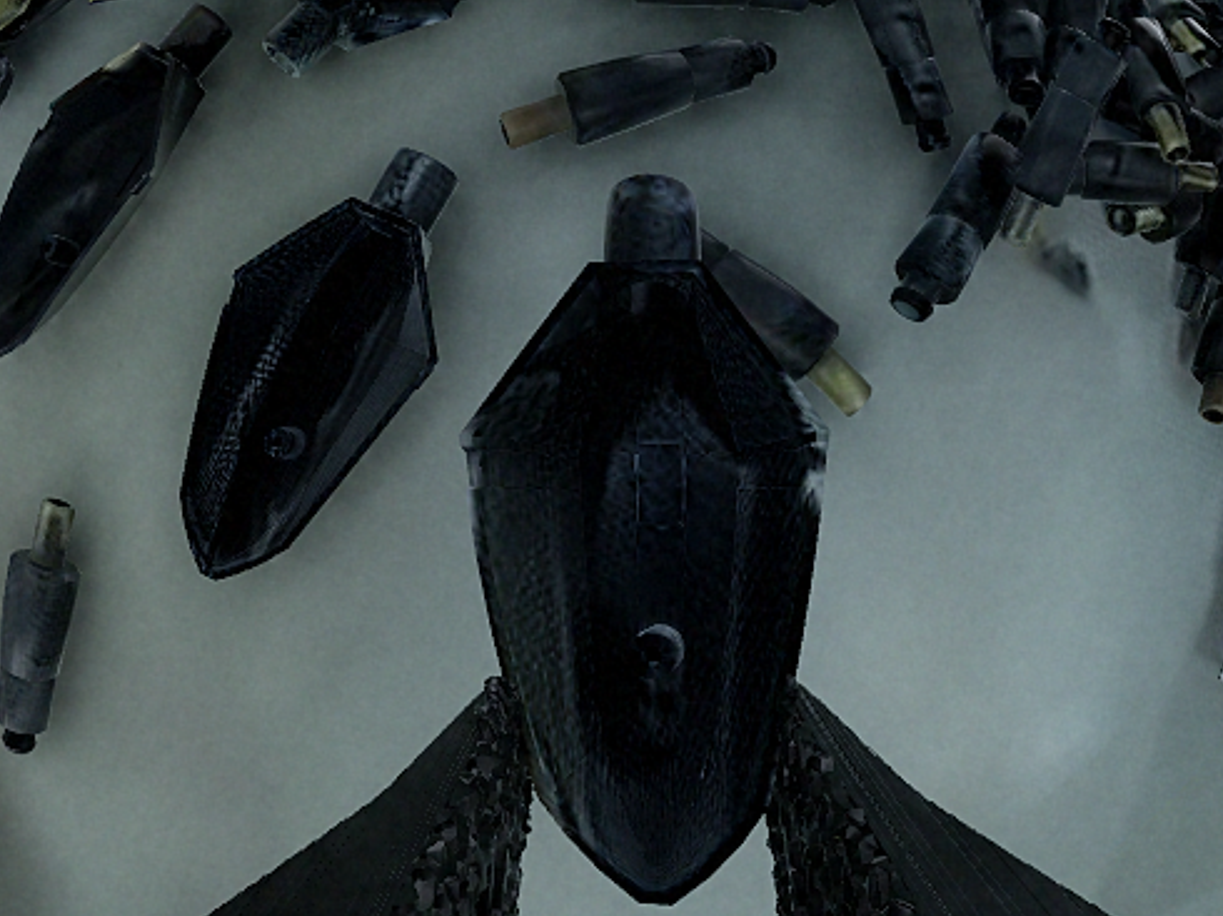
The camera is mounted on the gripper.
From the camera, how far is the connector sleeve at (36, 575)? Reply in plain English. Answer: About 0.121 m from the camera.
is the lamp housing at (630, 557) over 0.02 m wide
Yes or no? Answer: Yes
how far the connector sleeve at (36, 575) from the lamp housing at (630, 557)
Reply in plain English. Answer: I get 0.142 m.
